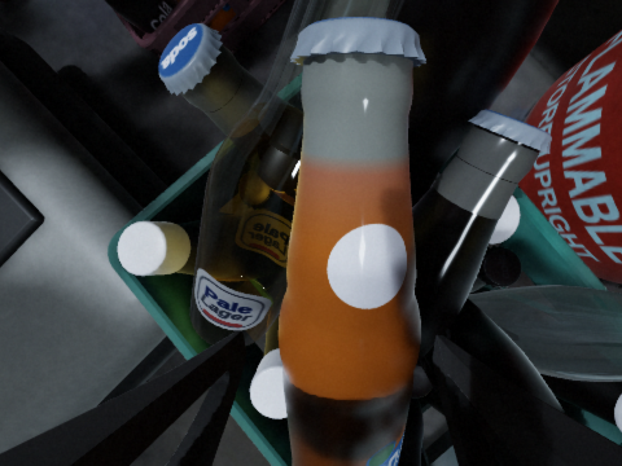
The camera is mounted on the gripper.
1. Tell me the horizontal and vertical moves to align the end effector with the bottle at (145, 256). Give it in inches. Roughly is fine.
left: 4, then up: 1
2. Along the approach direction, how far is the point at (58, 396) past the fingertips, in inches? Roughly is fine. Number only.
3
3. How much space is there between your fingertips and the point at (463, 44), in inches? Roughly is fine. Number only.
5
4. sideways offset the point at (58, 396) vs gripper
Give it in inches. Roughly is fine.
left: 10
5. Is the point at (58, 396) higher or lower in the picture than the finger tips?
Lower.
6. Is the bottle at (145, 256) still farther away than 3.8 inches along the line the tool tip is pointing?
No.
